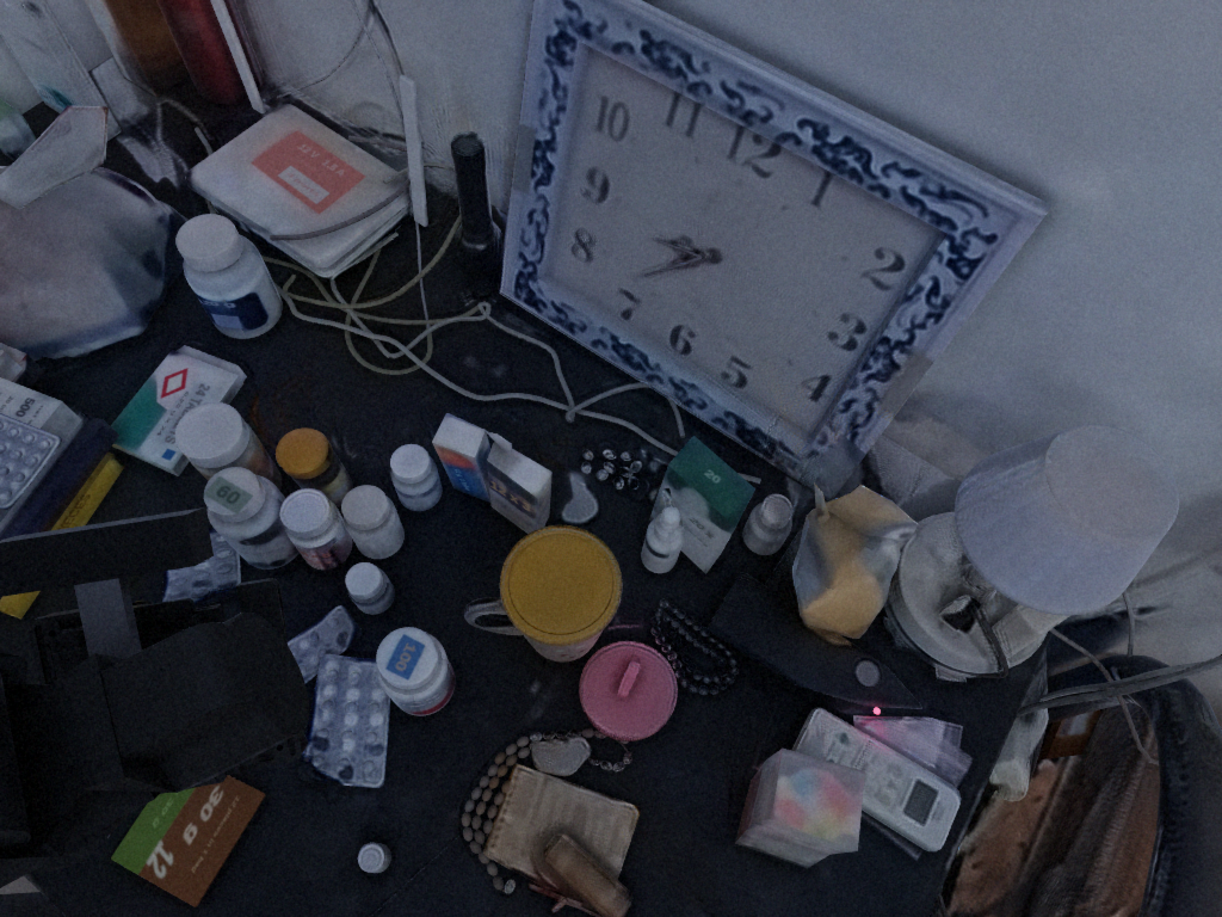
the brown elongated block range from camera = 566 mm
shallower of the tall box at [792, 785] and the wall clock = The tall box
